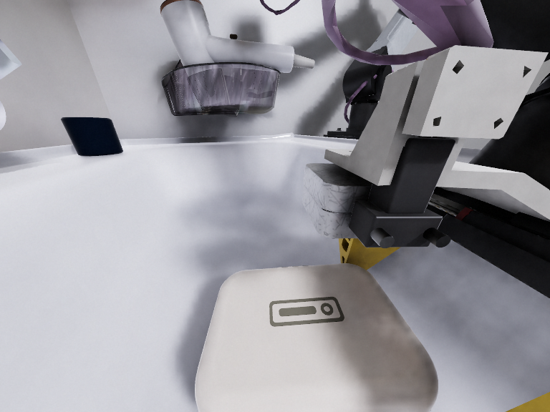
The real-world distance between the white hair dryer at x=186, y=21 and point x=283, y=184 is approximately 33 cm.
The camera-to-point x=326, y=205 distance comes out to 6 cm.
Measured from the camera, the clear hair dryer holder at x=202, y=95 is 33 cm away.
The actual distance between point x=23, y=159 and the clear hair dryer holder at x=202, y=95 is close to 26 cm.
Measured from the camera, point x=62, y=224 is 13 cm away.
